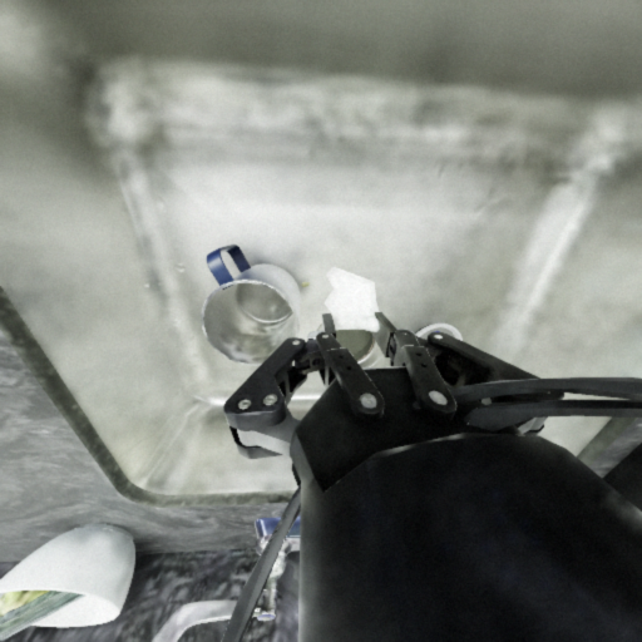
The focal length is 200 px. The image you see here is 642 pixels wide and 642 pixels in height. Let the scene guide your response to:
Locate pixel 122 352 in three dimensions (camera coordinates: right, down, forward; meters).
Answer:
(-0.215, 0.035, 0.215)

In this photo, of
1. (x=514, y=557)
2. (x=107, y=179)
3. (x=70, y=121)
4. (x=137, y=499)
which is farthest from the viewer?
(x=137, y=499)

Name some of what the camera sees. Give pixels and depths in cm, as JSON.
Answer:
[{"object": "curved grey tube", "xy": [222, 607], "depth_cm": 19.3}, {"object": "white bowl", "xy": [77, 554], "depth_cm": 19.8}, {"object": "cup", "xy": [248, 317], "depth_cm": 27.8}, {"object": "white paper scrap", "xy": [346, 301], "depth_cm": 16.7}]

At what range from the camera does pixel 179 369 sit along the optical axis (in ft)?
0.98

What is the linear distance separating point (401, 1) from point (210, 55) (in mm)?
145

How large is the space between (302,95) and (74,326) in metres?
0.29

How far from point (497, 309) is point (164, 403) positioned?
0.51m

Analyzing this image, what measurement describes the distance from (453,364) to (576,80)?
269mm

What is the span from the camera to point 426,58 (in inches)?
5.92

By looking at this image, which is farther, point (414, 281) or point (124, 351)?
point (414, 281)

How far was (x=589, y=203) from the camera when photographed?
0.23 meters

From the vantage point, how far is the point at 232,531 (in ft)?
0.84

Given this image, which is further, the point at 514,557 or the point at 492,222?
the point at 492,222

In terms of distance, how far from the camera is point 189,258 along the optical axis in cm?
25.0

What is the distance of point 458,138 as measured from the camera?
21.5 cm

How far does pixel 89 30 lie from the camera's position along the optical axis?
137mm

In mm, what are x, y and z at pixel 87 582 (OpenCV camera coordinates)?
(-223, 249, 189)

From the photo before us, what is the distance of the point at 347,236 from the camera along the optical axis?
0.25 m
